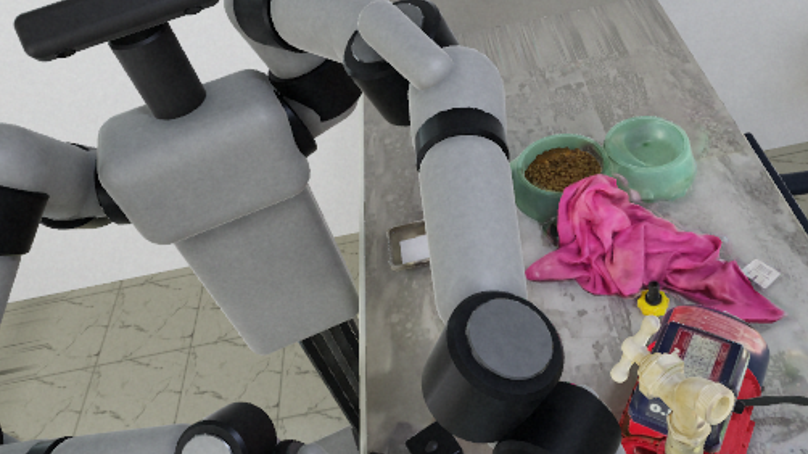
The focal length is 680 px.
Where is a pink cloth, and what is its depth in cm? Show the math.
Position in the image: (588, 222)
Edges: (557, 225), (778, 275)
Apparent size = √((778 - 557)² + (275 - 225)²) = 227 px
Physical size ≈ 28.7 cm
Depth = focal length · physical size / apparent size = 680 · 28.7 / 227 = 86.0 cm
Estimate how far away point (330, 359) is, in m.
1.25
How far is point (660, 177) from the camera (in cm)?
96.0
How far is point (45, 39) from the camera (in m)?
0.61
